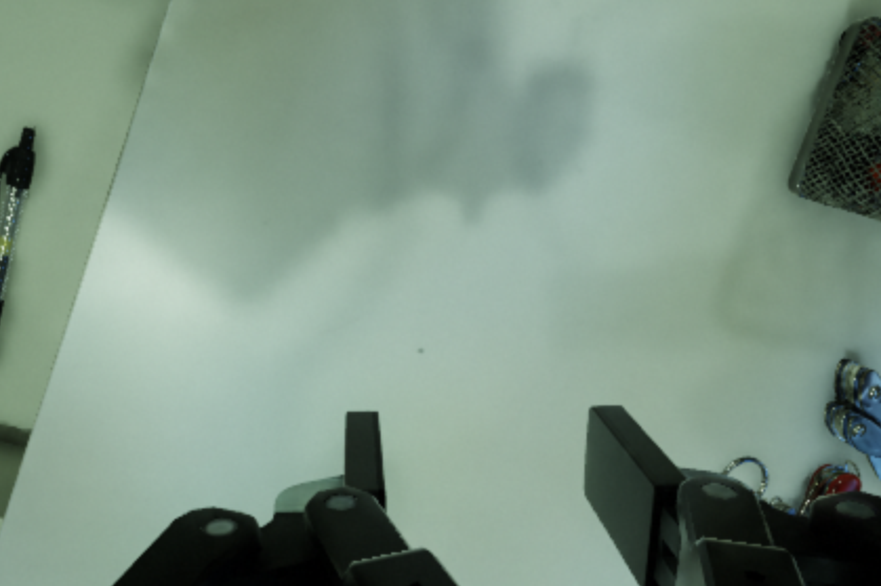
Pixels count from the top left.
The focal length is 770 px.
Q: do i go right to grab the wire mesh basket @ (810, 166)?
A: Yep.
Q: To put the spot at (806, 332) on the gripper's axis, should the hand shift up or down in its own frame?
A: Down.
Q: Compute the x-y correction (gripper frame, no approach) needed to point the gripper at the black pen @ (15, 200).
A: Left by 191 millimeters, up by 26 millimeters.
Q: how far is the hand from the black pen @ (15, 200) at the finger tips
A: Approximately 304 millimeters.
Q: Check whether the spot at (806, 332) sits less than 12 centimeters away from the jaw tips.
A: Nope.
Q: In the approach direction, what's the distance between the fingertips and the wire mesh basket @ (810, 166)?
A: Approximately 162 millimeters.
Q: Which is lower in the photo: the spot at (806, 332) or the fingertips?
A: The fingertips.
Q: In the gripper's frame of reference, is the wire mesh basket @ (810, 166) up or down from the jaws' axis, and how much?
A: Up by 47 millimeters.
